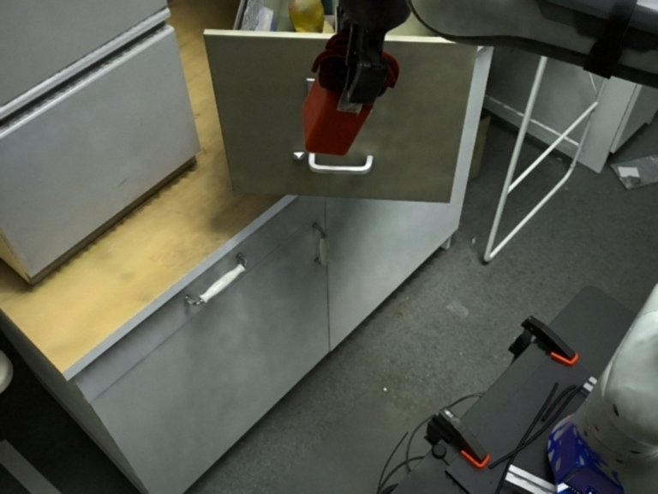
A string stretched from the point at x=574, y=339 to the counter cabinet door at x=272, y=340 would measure 0.71 metres.
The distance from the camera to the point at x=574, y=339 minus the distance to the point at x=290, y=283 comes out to -0.33 metres.
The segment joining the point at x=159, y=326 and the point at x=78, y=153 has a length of 0.35 metres.
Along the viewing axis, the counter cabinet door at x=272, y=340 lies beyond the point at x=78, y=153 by 0.58 metres.
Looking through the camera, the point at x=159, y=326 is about 1.26 metres away.
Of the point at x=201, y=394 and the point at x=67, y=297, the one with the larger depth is the point at x=201, y=394.
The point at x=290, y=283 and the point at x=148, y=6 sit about 0.71 metres from each other.
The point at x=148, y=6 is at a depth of 1.04 metres.
